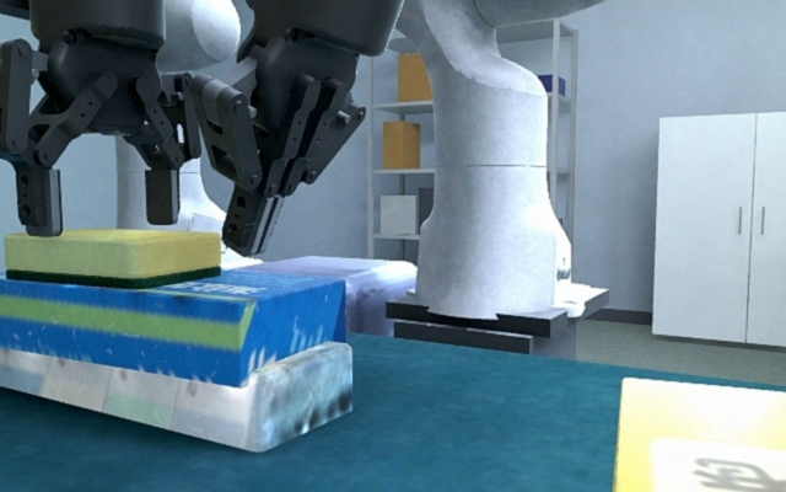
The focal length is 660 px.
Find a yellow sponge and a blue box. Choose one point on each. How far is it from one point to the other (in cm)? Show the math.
Yellow sponge: at (103, 267), depth ≈ 36.1 cm
Blue box: at (229, 346), depth ≈ 31.8 cm
Offset in the image plane ≈ 8.7 cm
Depth offset = 36.1 - 31.8 = 4.3 cm
Straight-line distance = √(offset in the image plane² + depth offset²) = √(8.7² + 4.3²) = 9.7 cm
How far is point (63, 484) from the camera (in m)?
0.288
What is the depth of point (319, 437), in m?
0.342
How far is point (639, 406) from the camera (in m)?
0.199
